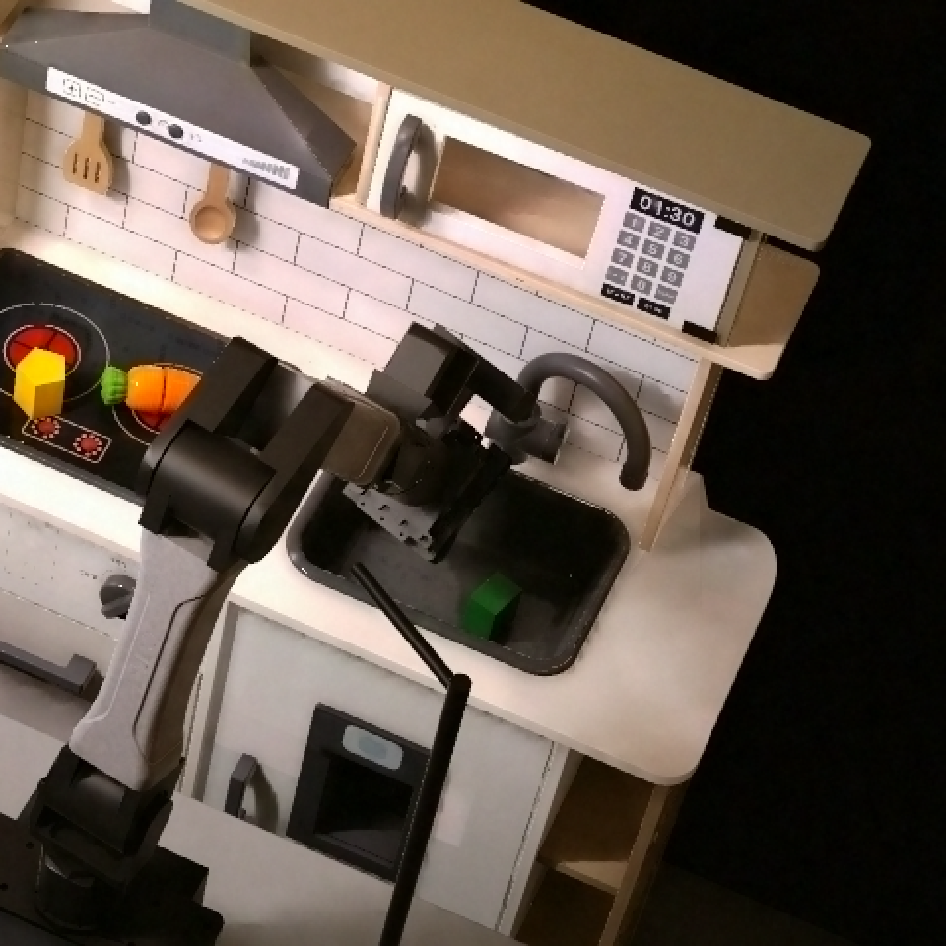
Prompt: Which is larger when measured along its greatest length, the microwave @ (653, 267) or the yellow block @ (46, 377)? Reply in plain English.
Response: Larger one: the microwave.

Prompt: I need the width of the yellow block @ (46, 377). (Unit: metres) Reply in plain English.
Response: Something like 0.04m.

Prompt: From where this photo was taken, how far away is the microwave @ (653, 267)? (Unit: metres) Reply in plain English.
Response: I'd say 2.59m.

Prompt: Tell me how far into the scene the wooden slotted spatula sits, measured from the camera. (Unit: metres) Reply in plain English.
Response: The wooden slotted spatula sits about 2.87m away.

